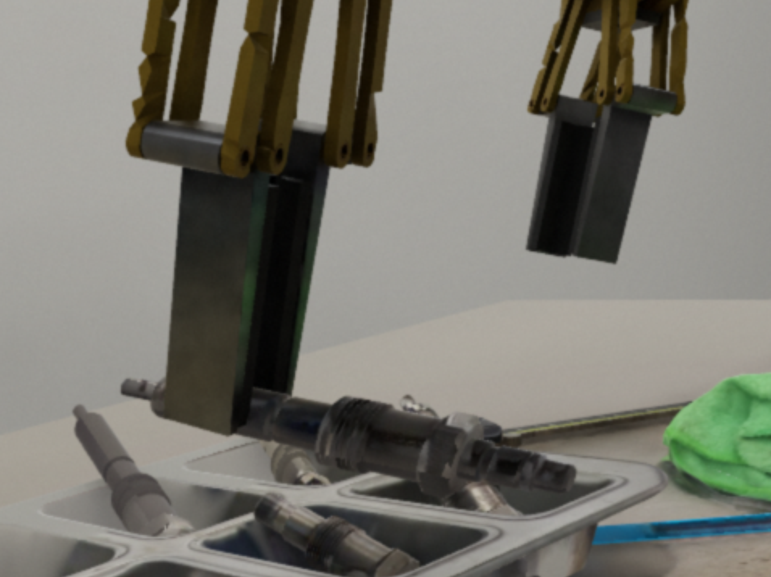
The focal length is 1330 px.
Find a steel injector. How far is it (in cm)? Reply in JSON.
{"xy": [441, 455], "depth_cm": 34.5}
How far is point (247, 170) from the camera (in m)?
0.325
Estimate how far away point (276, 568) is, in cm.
44.4
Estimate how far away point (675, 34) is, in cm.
62.6
